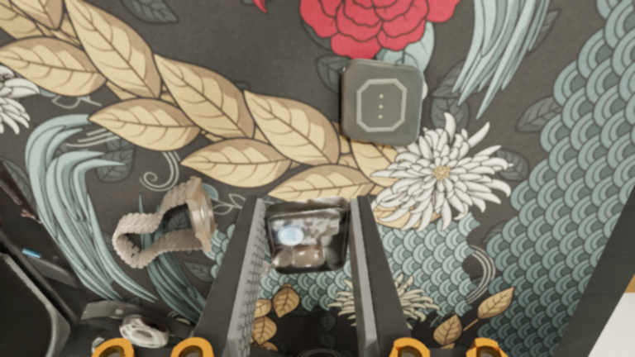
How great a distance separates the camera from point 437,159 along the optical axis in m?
0.202

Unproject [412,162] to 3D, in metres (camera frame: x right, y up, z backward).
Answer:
(0.051, 0.009, -0.204)

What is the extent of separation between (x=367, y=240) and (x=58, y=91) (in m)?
0.168

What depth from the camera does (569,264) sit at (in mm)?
244

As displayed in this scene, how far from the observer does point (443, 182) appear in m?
0.211

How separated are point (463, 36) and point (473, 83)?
23mm

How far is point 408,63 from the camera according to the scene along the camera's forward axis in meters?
0.174

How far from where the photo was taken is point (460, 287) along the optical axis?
0.854 feet

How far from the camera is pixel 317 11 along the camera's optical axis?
0.532ft

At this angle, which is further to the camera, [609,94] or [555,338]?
[555,338]

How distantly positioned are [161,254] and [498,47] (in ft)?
0.749

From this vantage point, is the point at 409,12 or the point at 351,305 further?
the point at 351,305

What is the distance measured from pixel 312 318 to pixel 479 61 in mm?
209

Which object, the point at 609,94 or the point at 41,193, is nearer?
the point at 609,94

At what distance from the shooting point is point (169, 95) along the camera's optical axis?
186 mm

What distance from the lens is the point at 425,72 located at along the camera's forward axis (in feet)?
0.577

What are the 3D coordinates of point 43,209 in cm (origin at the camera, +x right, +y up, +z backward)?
(-16.7, -1.9, -23.2)

